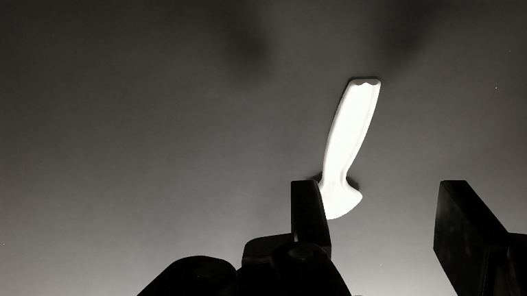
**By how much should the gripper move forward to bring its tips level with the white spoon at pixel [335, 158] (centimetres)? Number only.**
8.1

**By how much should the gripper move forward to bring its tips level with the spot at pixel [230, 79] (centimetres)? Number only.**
2.8

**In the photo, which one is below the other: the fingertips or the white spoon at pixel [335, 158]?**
the fingertips

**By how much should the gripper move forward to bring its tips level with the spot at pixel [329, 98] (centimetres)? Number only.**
3.9

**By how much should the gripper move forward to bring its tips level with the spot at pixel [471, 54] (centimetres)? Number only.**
1.8

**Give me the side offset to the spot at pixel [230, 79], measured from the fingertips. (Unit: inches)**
1.6 left

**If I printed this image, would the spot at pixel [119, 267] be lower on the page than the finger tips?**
yes

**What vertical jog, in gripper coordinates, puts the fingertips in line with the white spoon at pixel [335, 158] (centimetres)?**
1.5 down

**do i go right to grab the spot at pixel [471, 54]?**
yes

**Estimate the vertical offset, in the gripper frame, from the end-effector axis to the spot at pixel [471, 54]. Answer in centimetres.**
4.0 up

